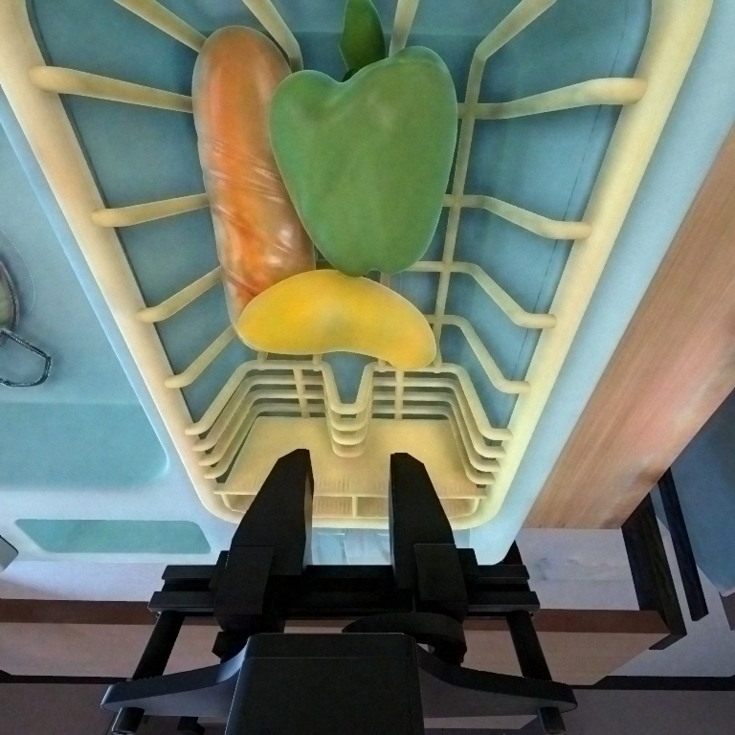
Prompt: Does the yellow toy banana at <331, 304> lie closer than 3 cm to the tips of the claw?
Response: No

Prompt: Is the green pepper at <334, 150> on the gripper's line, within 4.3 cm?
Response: No

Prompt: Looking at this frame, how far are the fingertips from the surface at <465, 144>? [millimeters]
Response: 122 mm

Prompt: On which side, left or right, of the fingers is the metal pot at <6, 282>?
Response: Left

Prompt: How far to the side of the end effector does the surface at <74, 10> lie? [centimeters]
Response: 5.9 cm left

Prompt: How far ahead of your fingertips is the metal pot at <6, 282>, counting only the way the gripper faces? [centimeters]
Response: 6.1 cm

